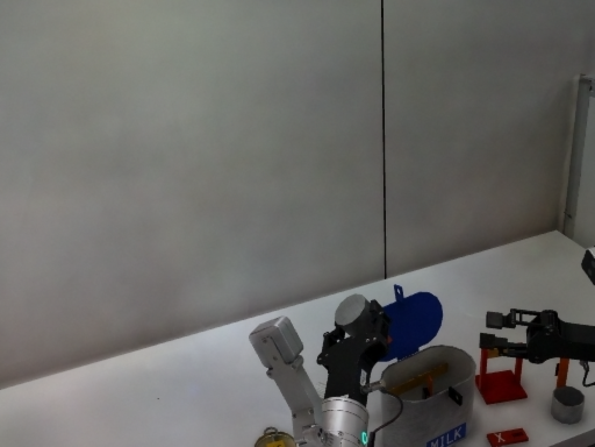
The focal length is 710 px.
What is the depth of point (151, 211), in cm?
121.2
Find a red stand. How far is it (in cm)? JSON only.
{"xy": [508, 388], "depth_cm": 115.2}
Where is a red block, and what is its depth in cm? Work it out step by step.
Pixel: (504, 434)
Opposite edges: (488, 441), (526, 434)
Apparent span = sqrt((526 - 488)^2 + (441 - 434)^2) = 39 px
Physical span ≈ 6.0 cm
Depth = focal length * physical span / apparent span = 710 * 6.0 / 39 = 109.2 cm
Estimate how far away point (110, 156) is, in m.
1.144
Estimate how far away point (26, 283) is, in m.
1.186
